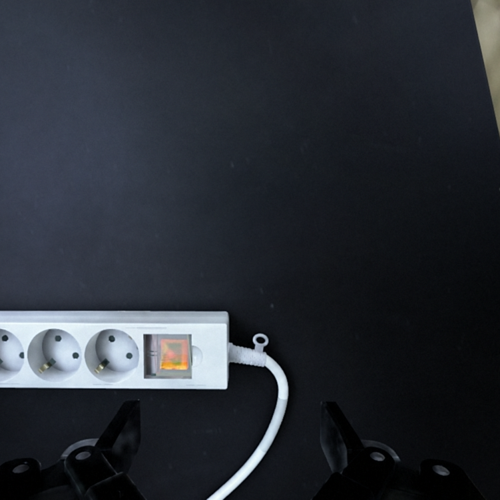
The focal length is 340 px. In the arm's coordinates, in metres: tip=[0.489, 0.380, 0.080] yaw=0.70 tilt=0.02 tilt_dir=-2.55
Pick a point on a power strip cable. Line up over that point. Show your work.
Power strip cable: at (273, 430)
Spot straight below the gripper: (232, 349)
Gap right in the image ≈ 0.033 m
Gap up in the image ≈ -0.072 m
Image right, in the arm's axes = (cos(yaw), sin(yaw)) = (cos(0.70), sin(0.70)) = (0.765, 0.644)
Image up, in the arm's axes = (-sin(yaw), cos(yaw)) = (-0.644, 0.765)
Move = gap right × image right + gap up × image up = 0.033 × (0.765, 0.644) + (-0.072) × (-0.644, 0.765) = (0.072, -0.034) m
Goal = tip + move = (0.489, 0.380) + (0.072, -0.034) = (0.561, 0.346) m
Length of the move = √(0.072² + (-0.034)²) = 0.080 m
Lined up to begin with (within 0.02 m)? 0.080 ≥ 0.02, so no
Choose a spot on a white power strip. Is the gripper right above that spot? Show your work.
White power strip: at (61, 350)
Spot straight below the gripper: (232, 349)
Gap right in the image ≈ -0.133 m
Gap up in the image ≈ -0.003 m
Image right, in the arm's axes = (cos(yaw), sin(yaw)) = (cos(0.70), sin(0.70)) = (0.765, 0.644)
Image up, in the arm's axes = (-sin(yaw), cos(yaw)) = (-0.644, 0.765)
Move = gap right × image right + gap up × image up = -0.133 × (0.765, 0.644) + (-0.003) × (-0.644, 0.765) = (-0.100, -0.088) m
Goal = tip + move = (0.489, 0.380) + (-0.100, -0.088) = (0.389, 0.292) m
Length of the move = √((-0.100)² + (-0.088)²) = 0.133 m
Lined up (within 0.02 m)? 0.133 ≥ 0.02, so no
